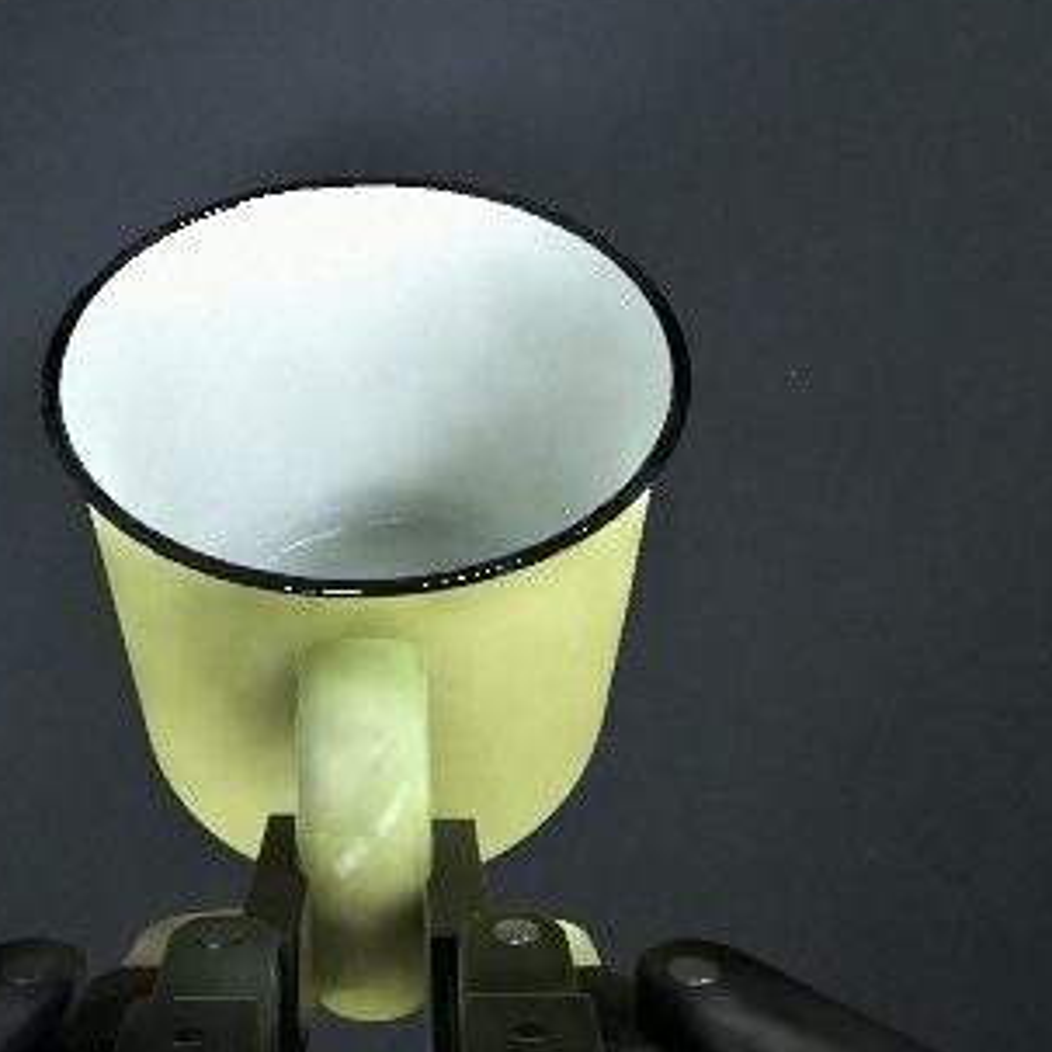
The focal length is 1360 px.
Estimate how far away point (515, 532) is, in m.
0.271
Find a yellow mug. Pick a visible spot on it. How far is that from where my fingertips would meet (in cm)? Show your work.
Where the fingertips would meet: pixel (371, 890), depth ≈ 18.5 cm
Yellow mug: pixel (446, 477), depth ≈ 27.4 cm
Ahead = object depth − fingertip depth = 27.4 − 18.5 = 8.9 cm
Right of the fingertips ≈ 1.3 cm
Down from the fingertips ≈ -4.9 cm
Total distance = √(ahead² + right² + down²) = √(8.9² + 1.3² + (-4.9)²) = 10.2 cm
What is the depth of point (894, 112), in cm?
28.8
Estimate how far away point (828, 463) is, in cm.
29.3
